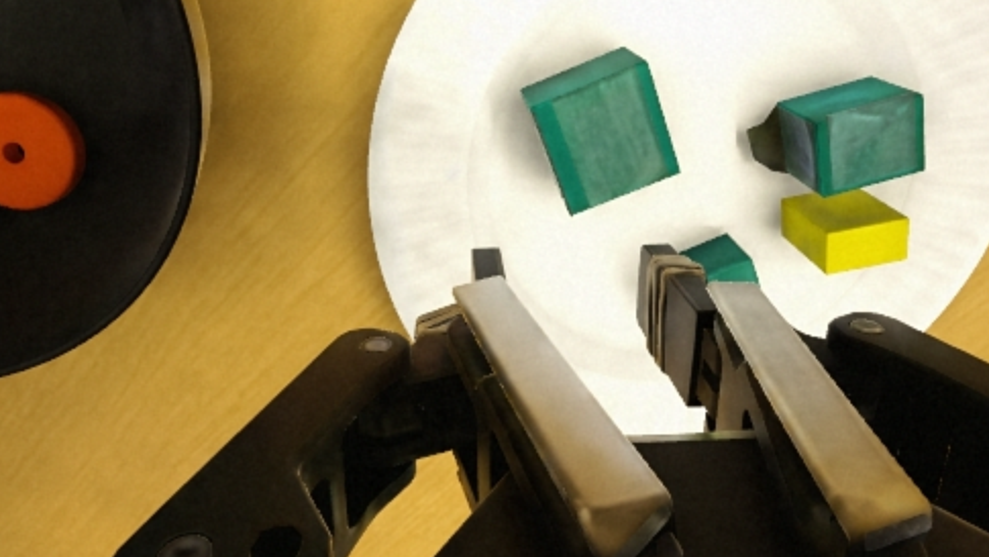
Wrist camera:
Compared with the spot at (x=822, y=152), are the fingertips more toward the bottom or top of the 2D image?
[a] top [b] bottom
b
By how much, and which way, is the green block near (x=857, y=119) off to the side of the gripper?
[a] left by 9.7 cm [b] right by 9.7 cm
b
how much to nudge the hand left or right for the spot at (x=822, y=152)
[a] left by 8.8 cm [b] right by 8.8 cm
b
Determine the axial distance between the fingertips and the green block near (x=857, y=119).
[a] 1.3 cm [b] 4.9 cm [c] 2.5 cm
b
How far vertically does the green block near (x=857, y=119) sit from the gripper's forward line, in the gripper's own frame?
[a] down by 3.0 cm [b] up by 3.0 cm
b
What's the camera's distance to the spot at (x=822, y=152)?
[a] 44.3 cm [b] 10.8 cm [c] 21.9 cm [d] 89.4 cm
c
